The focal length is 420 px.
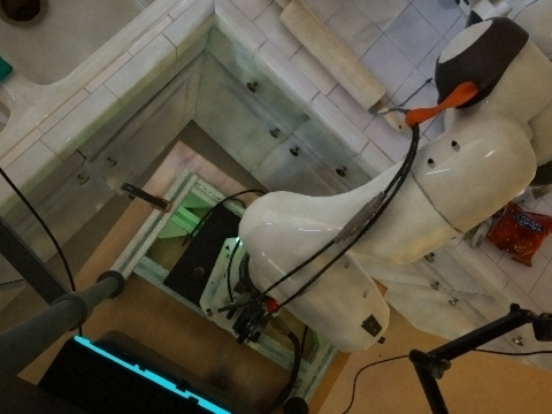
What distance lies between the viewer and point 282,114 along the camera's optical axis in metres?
1.062

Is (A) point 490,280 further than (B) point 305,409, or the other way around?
(A) point 490,280

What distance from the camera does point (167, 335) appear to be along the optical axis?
2.882 ft

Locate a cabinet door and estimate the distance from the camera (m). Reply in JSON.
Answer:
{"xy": [246, 133], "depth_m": 1.353}

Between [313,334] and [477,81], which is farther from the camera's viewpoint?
[313,334]

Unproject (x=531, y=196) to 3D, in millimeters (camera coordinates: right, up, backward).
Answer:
(622, 27, -1026)

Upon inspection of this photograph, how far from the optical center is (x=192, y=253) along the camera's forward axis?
867 millimetres

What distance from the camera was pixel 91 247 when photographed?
5.291 ft

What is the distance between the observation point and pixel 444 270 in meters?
1.134

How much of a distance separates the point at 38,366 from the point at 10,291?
623mm

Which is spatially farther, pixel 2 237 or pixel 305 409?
pixel 305 409

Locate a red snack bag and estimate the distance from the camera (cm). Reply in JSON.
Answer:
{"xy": [514, 231], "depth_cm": 96.1}

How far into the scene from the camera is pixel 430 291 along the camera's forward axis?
1.333 meters

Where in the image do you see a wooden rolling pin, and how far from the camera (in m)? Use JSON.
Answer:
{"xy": [306, 29], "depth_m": 0.865}

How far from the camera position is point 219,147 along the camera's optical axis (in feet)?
5.830

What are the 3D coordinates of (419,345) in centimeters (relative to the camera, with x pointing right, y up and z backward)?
(65.4, -63.3, -192.4)

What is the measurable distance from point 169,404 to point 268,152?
0.872m

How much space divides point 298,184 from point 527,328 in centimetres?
75.0

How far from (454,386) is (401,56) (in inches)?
63.84

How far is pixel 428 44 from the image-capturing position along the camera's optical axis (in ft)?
3.275
